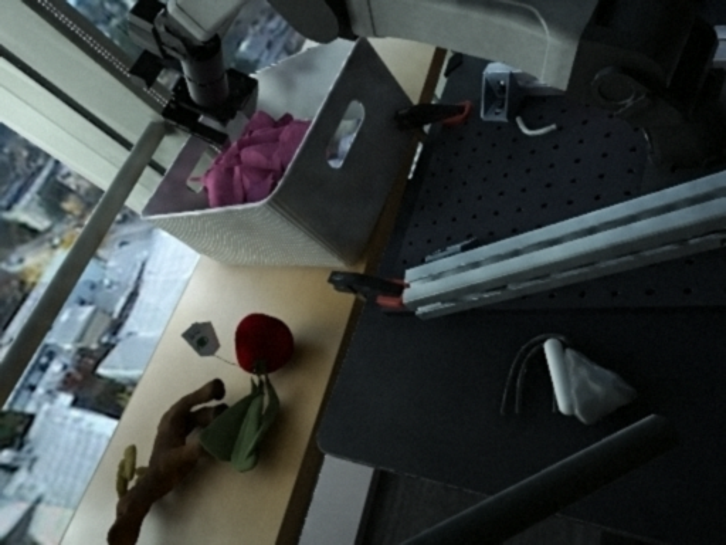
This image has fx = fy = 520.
Now find how far the red plush toy seen at (236, 426) is from pixel (689, 88).
Options: 55.5 centimetres | 100.7 centimetres
55.5 centimetres
Which object has the greater depth, pixel (600, 102) or the brown plush toy seen at (182, 461)?
Options: pixel (600, 102) | the brown plush toy seen at (182, 461)
the brown plush toy seen at (182, 461)
Report the depth value at the red plush toy seen at (236, 426).
Options: 62.0 centimetres | 89.6 centimetres
62.0 centimetres
How far is the brown plush toy seen at (182, 461) away from pixel (220, 92)?
Options: 22.0 centimetres | 50.8 centimetres | 33.5 centimetres | 77.1 centimetres
50.8 centimetres
Which is closer to where the photo was taken from, pixel (220, 92) or pixel (689, 88)?
Options: pixel (689, 88) | pixel (220, 92)
pixel (689, 88)
I'm wondering how far pixel (600, 102) is from pixel (572, 328).
Options: 18.2 centimetres | 41.4 centimetres | 12.1 centimetres | 27.5 centimetres
18.2 centimetres
What's the distance from my viewpoint to pixel (206, 433)?
Options: 40.7 centimetres | 27.0 centimetres | 61.4 centimetres
61.4 centimetres
In this picture, how far from the camera is pixel (281, 503)?
Options: 25.5 centimetres | 55.7 centimetres | 121.7 centimetres | 11.7 centimetres
55.7 centimetres
